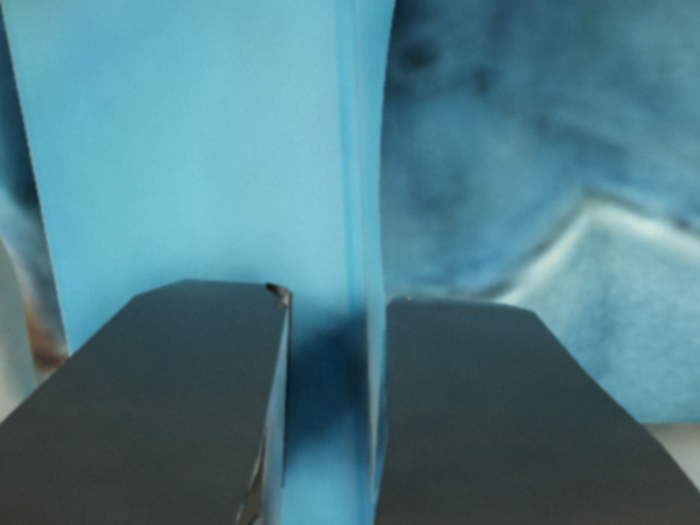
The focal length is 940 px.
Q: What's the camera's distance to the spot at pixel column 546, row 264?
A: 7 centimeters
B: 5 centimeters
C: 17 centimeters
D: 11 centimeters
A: D: 11 centimeters
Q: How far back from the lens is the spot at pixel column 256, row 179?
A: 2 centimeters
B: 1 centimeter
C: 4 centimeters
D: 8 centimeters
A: D: 8 centimeters
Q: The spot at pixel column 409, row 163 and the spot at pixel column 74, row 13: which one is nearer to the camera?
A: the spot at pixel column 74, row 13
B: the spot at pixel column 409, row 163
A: A: the spot at pixel column 74, row 13
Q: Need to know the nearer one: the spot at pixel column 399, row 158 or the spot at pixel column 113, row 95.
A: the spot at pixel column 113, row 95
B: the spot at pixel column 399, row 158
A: A: the spot at pixel column 113, row 95
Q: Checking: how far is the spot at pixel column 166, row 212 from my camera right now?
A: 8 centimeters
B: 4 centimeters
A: A: 8 centimeters
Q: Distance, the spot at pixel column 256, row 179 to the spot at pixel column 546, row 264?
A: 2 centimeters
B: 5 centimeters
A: B: 5 centimeters
